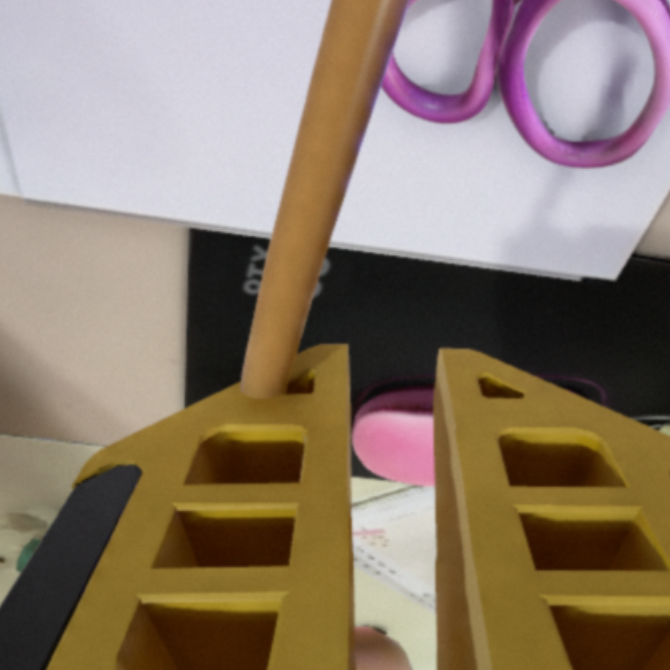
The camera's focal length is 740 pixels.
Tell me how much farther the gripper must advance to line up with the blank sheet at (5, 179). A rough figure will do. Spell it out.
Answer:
Fourteen centimetres
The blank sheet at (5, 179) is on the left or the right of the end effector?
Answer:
Left
